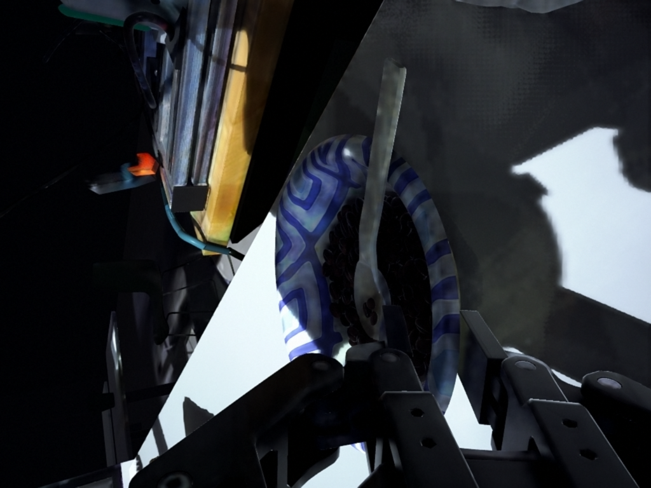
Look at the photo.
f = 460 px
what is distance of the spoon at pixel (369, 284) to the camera 0.247 m.
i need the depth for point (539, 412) Looks like 0.095 m.
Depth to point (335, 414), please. The camera is 0.118 m from point (335, 414).
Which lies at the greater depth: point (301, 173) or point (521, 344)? Point (301, 173), I'd say.
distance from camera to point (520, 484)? I'd say 0.085 m.
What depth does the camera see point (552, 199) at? Somewhere near 0.160 m.
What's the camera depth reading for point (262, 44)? Looks like 0.386 m.
